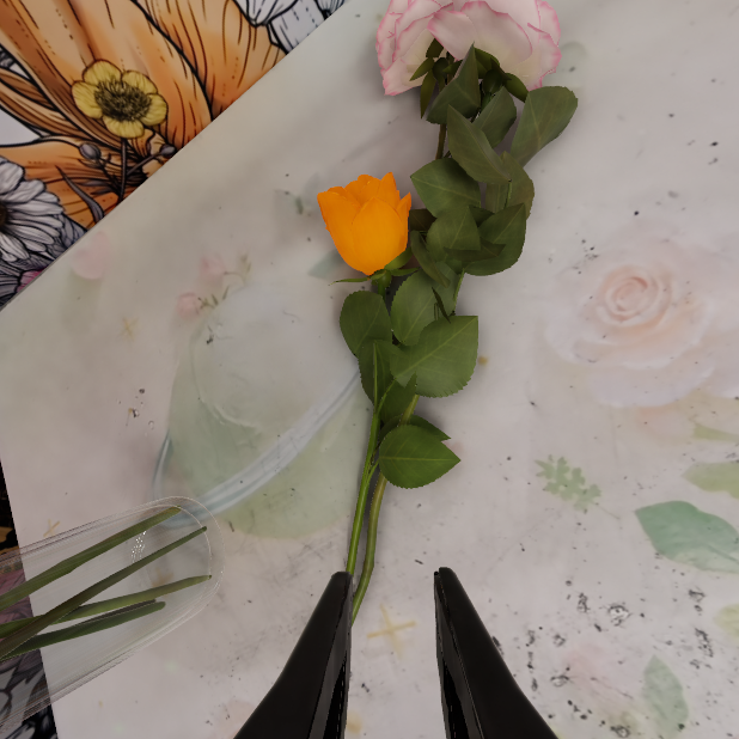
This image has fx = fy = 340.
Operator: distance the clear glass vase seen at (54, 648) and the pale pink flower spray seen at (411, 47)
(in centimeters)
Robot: 37.4
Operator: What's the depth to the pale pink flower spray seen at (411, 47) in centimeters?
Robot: 21.4
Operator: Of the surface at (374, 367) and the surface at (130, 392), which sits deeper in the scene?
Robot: surface at (130, 392)
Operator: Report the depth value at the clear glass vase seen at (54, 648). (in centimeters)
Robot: 15.1
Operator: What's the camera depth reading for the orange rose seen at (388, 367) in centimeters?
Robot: 21.0
